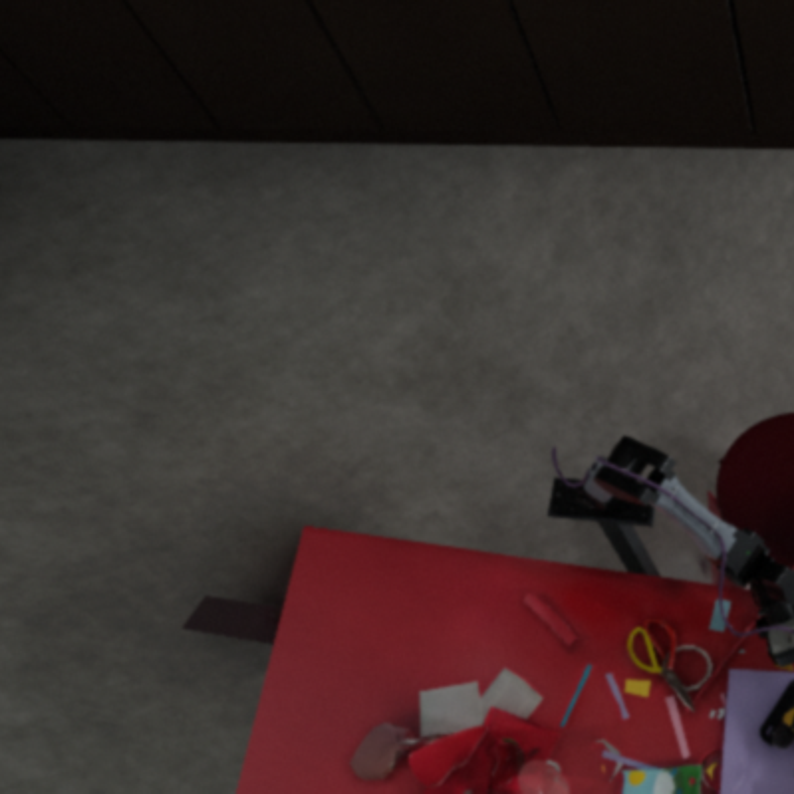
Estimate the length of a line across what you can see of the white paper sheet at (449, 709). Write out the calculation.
Physical size ~ 11.8 cm
Edge pixels: (420, 713), (480, 705)
Size in the image = sqrt((480 - 420)**2 + (713 - 705)**2) = 61 px
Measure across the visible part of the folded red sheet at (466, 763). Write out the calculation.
Physical size ~ 19.5 cm
Edge pixels: (419, 781), (517, 745)
Size in the image = sqrt((517 - 419)**2 + (781 - 745)**2) = 104 px
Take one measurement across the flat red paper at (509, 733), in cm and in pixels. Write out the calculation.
Physical size ~ 14.0 cm
Edge pixels: (484, 720), (549, 753)
Size in the image = sqrt((549 - 484)**2 + (753 - 720)**2) = 73 px
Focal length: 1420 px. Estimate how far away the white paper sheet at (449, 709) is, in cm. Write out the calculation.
Distance from the camera = focal length * physical size / size in the image = 1420 * 11.8 / 61 = 274.7 cm
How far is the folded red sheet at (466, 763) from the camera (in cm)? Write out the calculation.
Distance from the camera = focal length * physical size / size in the image = 1420 * 19.5 / 104 = 266.2 cm
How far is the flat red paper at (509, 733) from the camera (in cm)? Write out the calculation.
Distance from the camera = focal length * physical size / size in the image = 1420 * 14.0 / 73 = 272.3 cm
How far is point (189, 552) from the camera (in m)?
3.88
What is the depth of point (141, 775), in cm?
365.5
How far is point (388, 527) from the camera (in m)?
3.75
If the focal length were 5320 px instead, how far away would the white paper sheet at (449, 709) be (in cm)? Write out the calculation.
Distance from the camera = focal length * physical size / size in the image = 5320 * 11.8 / 61 = 1029.1 cm
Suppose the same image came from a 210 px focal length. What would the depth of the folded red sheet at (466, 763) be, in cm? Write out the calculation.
Distance from the camera = focal length * physical size / size in the image = 210 * 19.5 / 104 = 39.4 cm
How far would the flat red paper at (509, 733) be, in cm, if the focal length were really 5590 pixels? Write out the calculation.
Distance from the camera = focal length * physical size / size in the image = 5590 * 14.0 / 73 = 1072.1 cm
